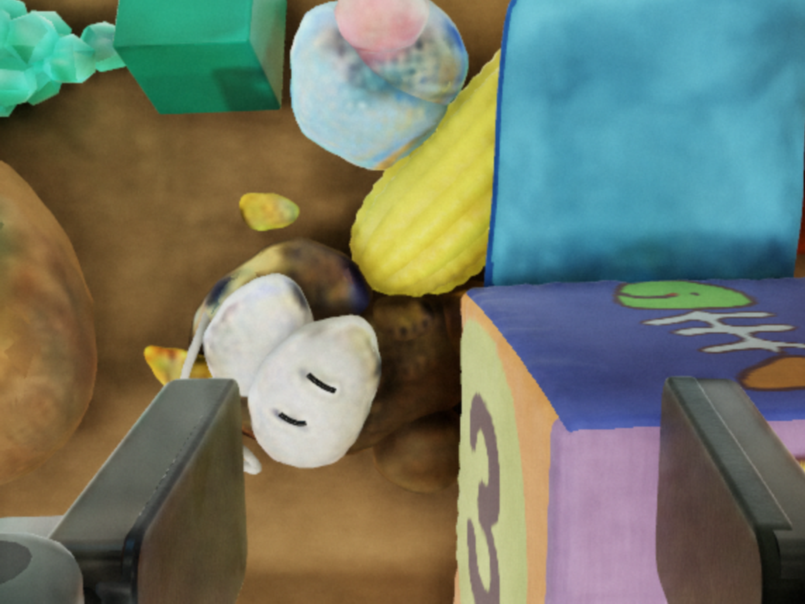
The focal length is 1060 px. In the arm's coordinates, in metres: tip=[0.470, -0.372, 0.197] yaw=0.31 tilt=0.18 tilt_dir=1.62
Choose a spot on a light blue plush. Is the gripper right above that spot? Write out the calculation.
Light blue plush: at (406, 64)
Going straight down, the gripper lands at: (424, 345)
Gap right in the picture ~ -0.005 m
Gap up in the picture ~ 0.057 m
Picture right, in the arm's axes = (cos(yaw), sin(yaw)) = (cos(0.31), sin(0.31)) = (0.952, 0.305)
Picture up, in the arm's axes = (-sin(yaw), cos(yaw)) = (-0.305, 0.952)
Move = gap right * picture right + gap up * picture up = -0.005 * (0.952, 0.305) + 0.057 * (-0.305, 0.952) = (-0.022, 0.053) m
Goal = tip + move = (0.470, -0.372) + (-0.022, 0.053) = (0.448, -0.319) m
Length of the move = sqrt((-0.022)**2 + 0.053**2) = 0.057 m
Lined up (within 0.02 m)? 0.057 >= 0.02, so no
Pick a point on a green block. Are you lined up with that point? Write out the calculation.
Green block: at (175, 21)
Going straight down, the gripper lands at: (424, 345)
Gap right in the picture ~ -0.052 m
Gap up in the picture ~ 0.067 m
Picture right, in the arm's axes = (cos(yaw), sin(yaw)) = (cos(0.31), sin(0.31)) = (0.952, 0.305)
Picture up, in the arm's axes = (-sin(yaw), cos(yaw)) = (-0.305, 0.952)
Move = gap right * picture right + gap up * picture up = -0.052 * (0.952, 0.305) + 0.067 * (-0.305, 0.952) = (-0.070, 0.048) m
Goal = tip + move = (0.470, -0.372) + (-0.070, 0.048) = (0.400, -0.324) m
Length of the move = sqrt((-0.070)**2 + 0.048**2) = 0.085 m
Lined up (within 0.02 m)? 0.085 >= 0.02, so no
